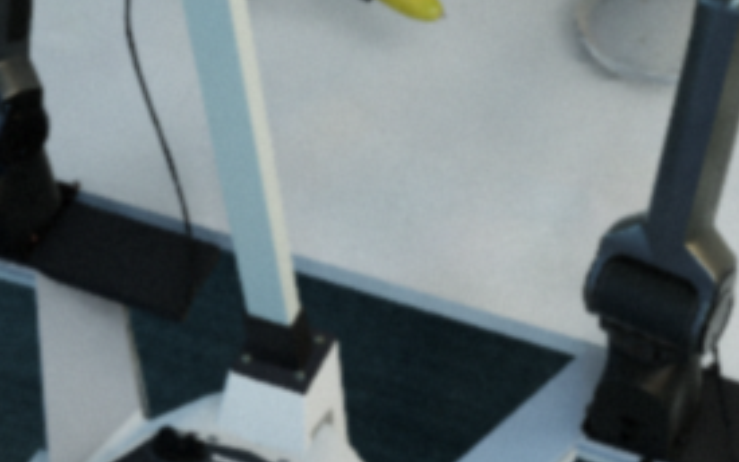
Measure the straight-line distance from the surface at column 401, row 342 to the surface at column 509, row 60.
approx 2.6 feet

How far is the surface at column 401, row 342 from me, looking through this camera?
It's about 7.7 feet away.

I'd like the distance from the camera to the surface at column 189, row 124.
Approximately 5.2 feet.

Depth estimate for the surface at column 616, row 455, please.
4.3 feet from the camera.

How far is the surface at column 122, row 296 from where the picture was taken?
4.8 feet from the camera.

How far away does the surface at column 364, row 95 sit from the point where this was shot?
Approximately 5.2 feet.

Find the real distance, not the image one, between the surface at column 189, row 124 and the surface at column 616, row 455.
About 1.8 feet, straight-line.

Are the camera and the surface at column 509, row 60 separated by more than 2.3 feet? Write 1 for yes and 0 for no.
1

